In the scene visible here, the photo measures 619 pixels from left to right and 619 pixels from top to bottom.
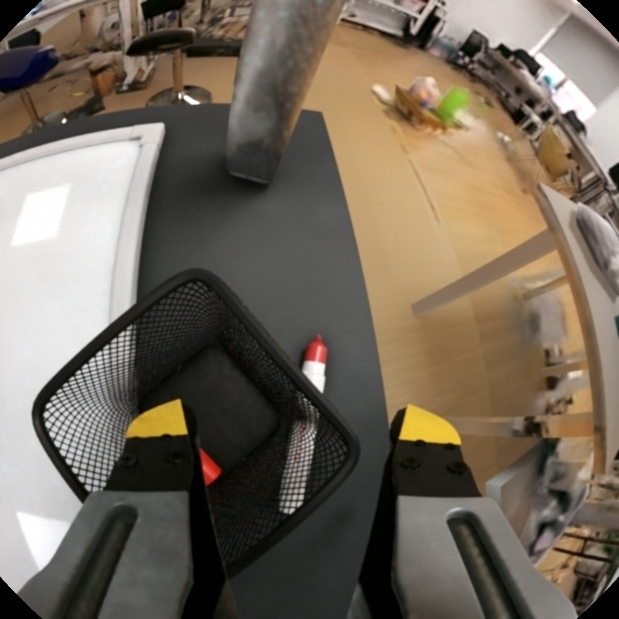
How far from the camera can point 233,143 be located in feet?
0.578

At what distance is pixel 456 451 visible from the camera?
0.065 m

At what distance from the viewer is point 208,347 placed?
0.568ft

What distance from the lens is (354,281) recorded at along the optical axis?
0.721ft

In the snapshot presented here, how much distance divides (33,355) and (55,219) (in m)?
0.109

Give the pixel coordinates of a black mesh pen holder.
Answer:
(198, 382)

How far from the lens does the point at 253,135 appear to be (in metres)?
0.167

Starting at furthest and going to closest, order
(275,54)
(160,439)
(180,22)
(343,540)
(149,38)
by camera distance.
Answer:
(180,22) > (149,38) > (343,540) > (275,54) > (160,439)

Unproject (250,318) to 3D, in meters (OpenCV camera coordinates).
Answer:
(-0.017, 0.003, 0.081)

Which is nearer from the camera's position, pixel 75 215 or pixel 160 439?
pixel 160 439

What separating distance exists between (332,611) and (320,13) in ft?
1.308

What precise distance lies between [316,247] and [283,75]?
0.131 meters

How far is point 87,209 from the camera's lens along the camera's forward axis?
16.5 centimetres

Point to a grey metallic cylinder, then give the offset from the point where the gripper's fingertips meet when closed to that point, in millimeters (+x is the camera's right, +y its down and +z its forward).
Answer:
[282, 54], offset (-7, -186, -17)

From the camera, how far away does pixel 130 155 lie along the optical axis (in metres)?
0.188

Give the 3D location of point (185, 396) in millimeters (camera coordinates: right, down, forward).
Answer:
(-78, 55, 160)

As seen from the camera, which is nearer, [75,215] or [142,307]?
[142,307]

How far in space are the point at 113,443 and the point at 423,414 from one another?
0.572 feet

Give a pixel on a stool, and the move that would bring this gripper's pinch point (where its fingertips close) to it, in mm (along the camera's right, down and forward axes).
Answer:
(167, 97), offset (-759, -1196, 956)

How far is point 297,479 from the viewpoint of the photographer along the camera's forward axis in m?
0.151
